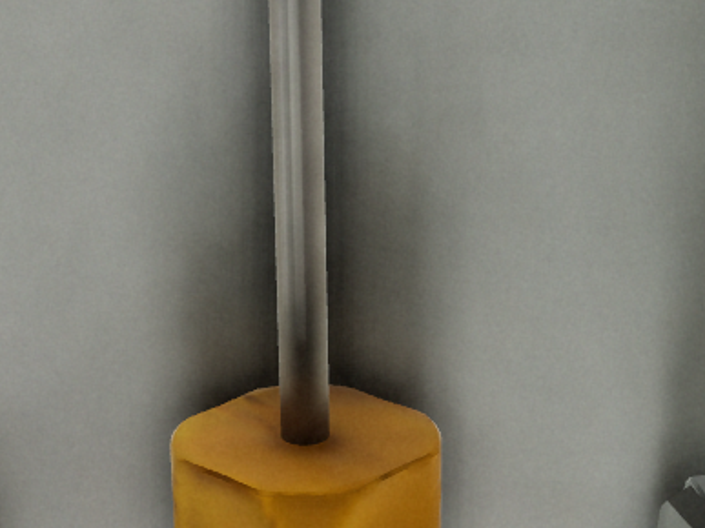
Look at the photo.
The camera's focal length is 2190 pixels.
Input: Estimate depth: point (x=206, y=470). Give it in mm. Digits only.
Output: 137
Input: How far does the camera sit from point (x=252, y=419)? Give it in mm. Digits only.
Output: 144
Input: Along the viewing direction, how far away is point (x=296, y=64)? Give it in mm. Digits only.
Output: 131
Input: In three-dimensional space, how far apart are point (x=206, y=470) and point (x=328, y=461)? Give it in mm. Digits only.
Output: 8
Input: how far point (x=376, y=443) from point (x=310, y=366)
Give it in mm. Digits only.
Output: 7
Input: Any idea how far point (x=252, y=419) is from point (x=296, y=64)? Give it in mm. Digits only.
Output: 26
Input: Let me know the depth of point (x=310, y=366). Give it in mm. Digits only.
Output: 138
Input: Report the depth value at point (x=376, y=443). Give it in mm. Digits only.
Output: 140
